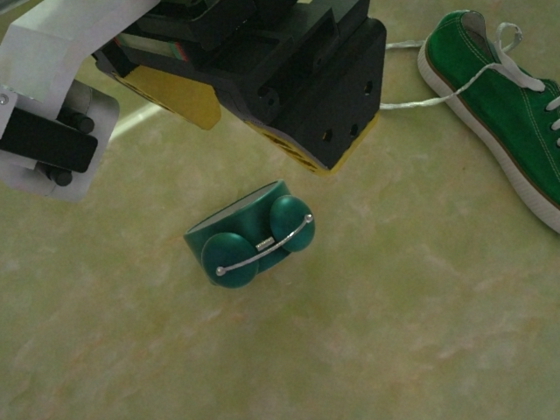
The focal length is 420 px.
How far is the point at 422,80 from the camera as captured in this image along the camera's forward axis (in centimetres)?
41.5

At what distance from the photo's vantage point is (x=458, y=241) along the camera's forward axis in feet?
1.25

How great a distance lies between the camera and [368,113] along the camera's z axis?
0.550 feet

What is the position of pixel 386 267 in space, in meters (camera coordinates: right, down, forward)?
(0.095, 0.051, 0.370)

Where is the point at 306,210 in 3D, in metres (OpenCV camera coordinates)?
(0.018, 0.000, 0.282)

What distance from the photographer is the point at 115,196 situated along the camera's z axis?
1.181 feet

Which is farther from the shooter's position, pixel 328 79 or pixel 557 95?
pixel 557 95

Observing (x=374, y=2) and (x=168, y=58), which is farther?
(x=374, y=2)

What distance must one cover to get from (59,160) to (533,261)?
40.2cm

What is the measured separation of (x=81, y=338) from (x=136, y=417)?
76 millimetres

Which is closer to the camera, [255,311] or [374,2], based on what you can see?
[255,311]

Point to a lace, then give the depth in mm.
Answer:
(535,82), 347 mm

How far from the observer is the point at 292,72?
0.471 feet

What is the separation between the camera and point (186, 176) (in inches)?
14.57

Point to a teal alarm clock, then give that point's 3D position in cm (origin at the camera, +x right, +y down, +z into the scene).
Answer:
(268,224), at (-0.8, 1.0, 28.1)

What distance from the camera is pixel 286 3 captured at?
136mm

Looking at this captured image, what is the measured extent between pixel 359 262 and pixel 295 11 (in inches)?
10.36

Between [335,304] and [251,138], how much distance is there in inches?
6.59

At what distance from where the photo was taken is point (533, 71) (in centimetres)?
43.0
